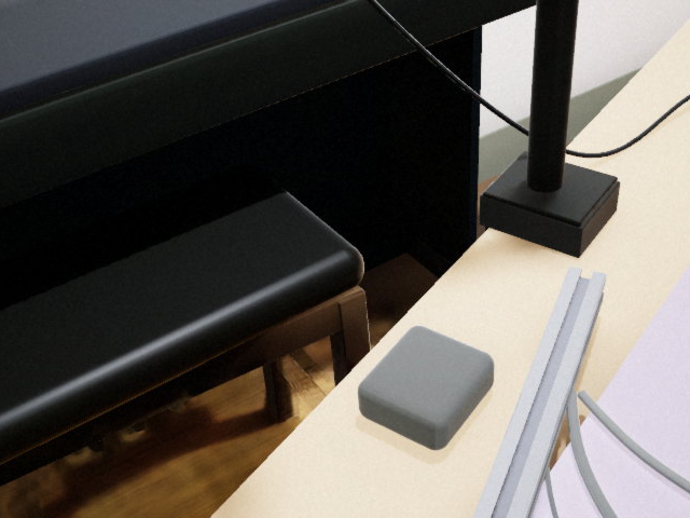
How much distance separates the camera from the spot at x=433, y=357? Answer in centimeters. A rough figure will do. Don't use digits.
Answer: Fifty-nine centimetres.
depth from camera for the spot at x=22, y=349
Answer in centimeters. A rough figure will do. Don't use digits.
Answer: One hundred five centimetres.
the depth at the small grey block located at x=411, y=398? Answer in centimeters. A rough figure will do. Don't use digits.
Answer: Fifty-six centimetres.
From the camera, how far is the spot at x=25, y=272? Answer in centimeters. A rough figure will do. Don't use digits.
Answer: One hundred sixteen centimetres.
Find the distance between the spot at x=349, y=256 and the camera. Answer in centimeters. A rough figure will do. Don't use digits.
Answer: One hundred fifteen centimetres.
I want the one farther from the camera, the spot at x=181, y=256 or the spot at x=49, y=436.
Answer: The spot at x=181, y=256.
